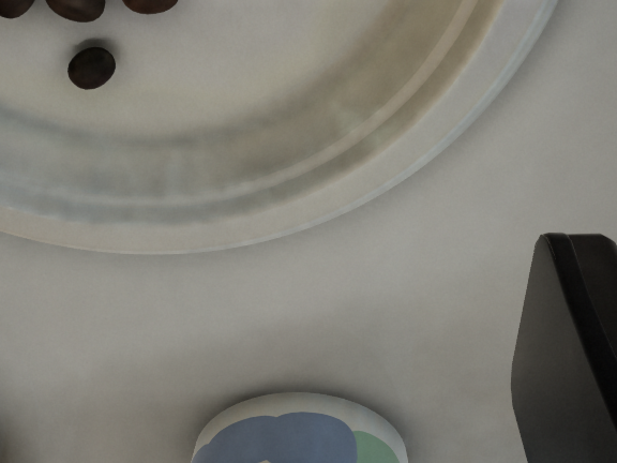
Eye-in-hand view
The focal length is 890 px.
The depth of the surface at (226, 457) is 0.225 m.
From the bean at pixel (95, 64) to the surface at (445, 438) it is 0.144 m.
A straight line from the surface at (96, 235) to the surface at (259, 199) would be 0.034 m long.
